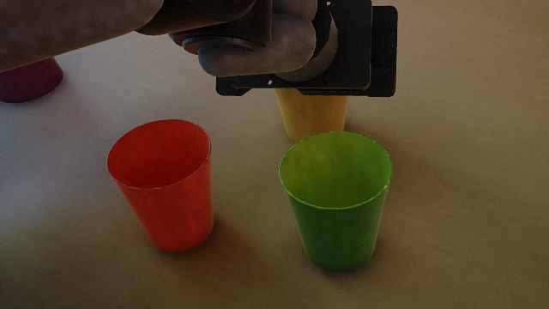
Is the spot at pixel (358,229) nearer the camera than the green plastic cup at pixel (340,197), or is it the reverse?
the spot at pixel (358,229)

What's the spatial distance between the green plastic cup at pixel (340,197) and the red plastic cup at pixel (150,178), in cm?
~15.2 cm

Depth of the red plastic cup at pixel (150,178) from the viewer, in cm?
~50.8 cm

